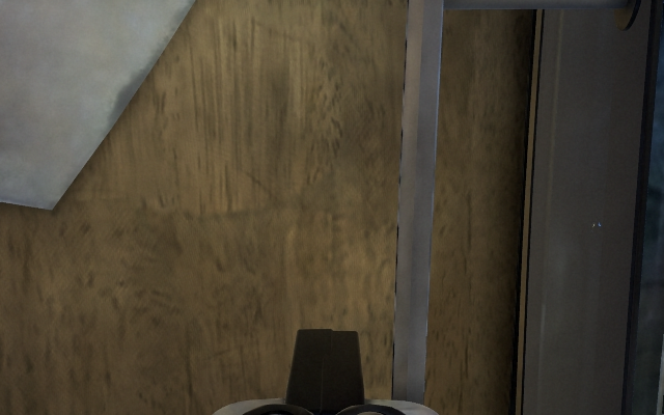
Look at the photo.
> How far is the surface at x=208, y=245 beyond where the jaws currently end, along the gripper axis, in metres?
0.136
> To get the tool pointing straight at the surface at x=368, y=52, which way do I go and by how much, in metres? Positive means right and down.
(+0.016, -0.068)
> Compared with the jaws, is the surface at x=48, y=251 on the left or the right?
left
> How far to the side of the end effector does the surface at x=208, y=245 lie, in metres? Count right as positive.
-0.047
